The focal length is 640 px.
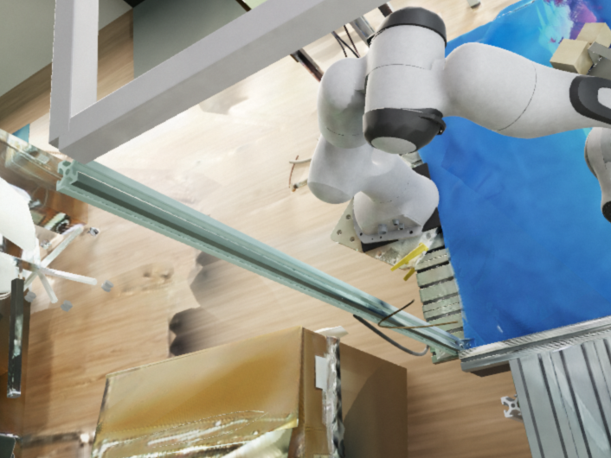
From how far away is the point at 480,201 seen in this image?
4.882ft

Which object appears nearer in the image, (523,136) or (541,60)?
(523,136)

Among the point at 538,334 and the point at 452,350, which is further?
the point at 452,350

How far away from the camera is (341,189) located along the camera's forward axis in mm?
1242

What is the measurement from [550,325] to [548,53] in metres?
0.643

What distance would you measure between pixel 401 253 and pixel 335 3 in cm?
113.0

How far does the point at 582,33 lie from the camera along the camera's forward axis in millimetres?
1445

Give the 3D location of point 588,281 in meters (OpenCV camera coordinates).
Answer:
(0.573, 0.107, 1.307)

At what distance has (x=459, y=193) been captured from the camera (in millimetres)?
1509

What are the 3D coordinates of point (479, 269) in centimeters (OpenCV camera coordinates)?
(38.8, 9.1, 143.5)

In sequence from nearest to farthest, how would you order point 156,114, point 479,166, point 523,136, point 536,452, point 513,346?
point 156,114
point 523,136
point 536,452
point 513,346
point 479,166

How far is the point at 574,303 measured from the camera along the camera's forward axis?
1.306 meters

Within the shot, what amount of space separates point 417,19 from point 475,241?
65.0 centimetres

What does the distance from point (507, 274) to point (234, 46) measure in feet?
3.516

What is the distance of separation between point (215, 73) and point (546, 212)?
108.8 centimetres

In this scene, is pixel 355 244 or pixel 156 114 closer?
pixel 156 114

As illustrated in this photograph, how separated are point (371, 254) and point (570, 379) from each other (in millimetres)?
549

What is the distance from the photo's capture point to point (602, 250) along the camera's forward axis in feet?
4.313

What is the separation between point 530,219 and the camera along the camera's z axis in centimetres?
141.4

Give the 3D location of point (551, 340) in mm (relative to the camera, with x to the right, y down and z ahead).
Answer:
(478, 217, 1248)

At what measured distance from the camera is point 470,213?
1.491m

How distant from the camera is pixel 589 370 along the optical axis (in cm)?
119.3

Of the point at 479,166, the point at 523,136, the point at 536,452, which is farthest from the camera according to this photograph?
the point at 479,166
